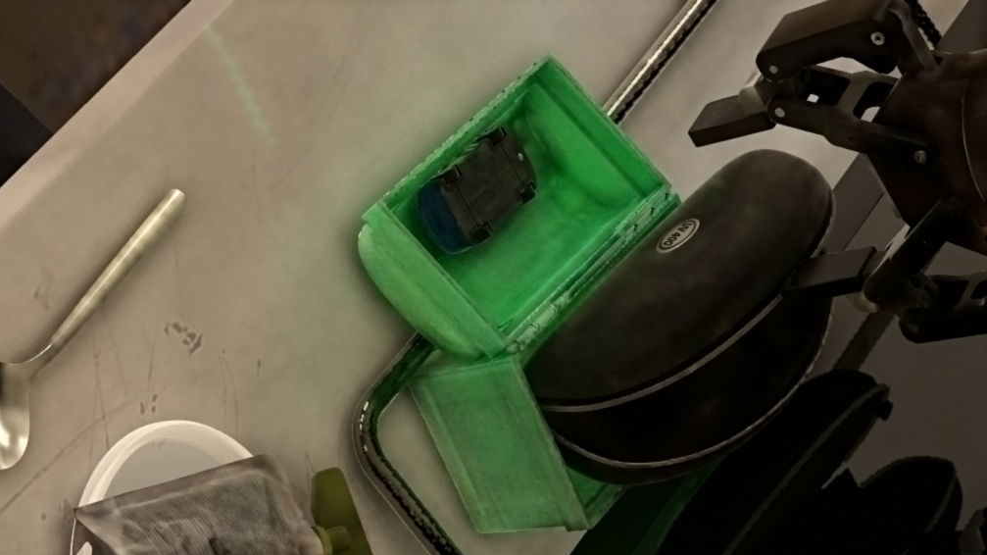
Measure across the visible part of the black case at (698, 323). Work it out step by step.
Physical span: about 8.9 cm
Opposite edges: (628, 253), (783, 408)
Span in pixels = sqrt((783 - 628)^2 + (408 - 253)^2) = 219 px
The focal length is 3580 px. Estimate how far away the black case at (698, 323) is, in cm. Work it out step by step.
Depth = focal length * physical span / span in pixels = 3580 * 8.9 / 219 = 145.5 cm
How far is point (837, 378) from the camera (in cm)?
146.8
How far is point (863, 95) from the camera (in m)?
1.334
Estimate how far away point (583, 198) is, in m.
1.499
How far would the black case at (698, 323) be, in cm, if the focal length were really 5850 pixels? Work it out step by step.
Depth = focal length * physical span / span in pixels = 5850 * 8.9 / 219 = 237.7 cm
